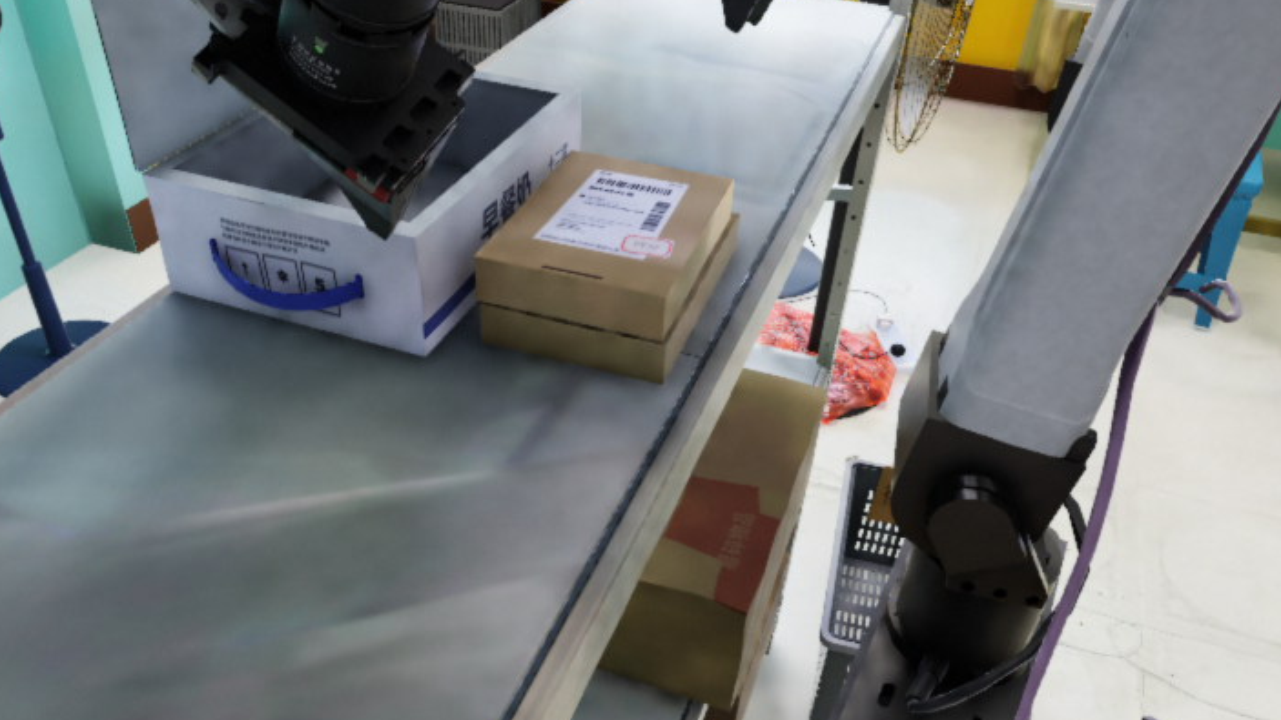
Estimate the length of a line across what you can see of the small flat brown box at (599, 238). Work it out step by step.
Real span ≈ 13.7 cm
Endpoints: (508, 219), (705, 261)
Span in the image = sqrt((705 - 508)^2 + (261 - 219)^2) = 201 px
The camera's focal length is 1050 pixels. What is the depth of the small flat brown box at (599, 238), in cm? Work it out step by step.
Depth = focal length * real span / span in the image = 1050 * 13.7 / 201 = 71.6 cm
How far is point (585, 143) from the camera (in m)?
0.98
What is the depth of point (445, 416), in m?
0.65
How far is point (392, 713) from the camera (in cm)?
47.7
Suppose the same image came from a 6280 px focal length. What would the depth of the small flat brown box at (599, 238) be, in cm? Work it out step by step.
Depth = focal length * real span / span in the image = 6280 * 13.7 / 201 = 428.0 cm
